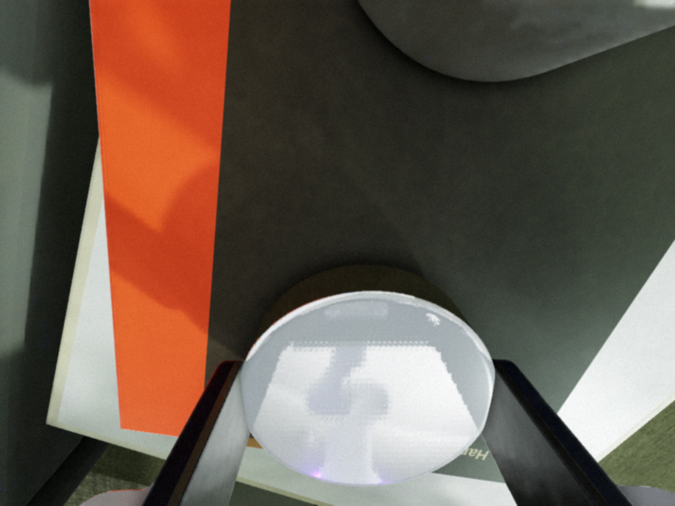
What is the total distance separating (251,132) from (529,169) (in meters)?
0.07

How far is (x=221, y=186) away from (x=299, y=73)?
0.03 metres

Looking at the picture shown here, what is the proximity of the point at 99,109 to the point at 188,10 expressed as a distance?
3.1cm

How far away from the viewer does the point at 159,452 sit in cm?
29.8

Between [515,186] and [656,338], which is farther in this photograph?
[656,338]

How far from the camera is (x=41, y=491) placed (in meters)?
0.46

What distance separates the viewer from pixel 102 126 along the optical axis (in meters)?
0.07

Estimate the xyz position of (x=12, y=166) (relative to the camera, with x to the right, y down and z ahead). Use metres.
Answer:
(-0.266, -0.071, 0.229)

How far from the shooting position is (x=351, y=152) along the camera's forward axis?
7.0cm

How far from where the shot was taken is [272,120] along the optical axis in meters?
0.07

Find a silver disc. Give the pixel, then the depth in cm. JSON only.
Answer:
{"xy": [381, 417], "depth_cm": 6.9}

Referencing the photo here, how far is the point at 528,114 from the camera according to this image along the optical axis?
0.07 metres

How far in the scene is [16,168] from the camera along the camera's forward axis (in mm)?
230

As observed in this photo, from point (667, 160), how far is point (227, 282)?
12.2 cm

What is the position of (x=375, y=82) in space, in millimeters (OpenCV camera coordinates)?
(9, -40, 65)

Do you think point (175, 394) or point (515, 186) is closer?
point (515, 186)

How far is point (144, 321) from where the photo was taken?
0.09m

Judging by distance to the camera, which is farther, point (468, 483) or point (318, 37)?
point (468, 483)
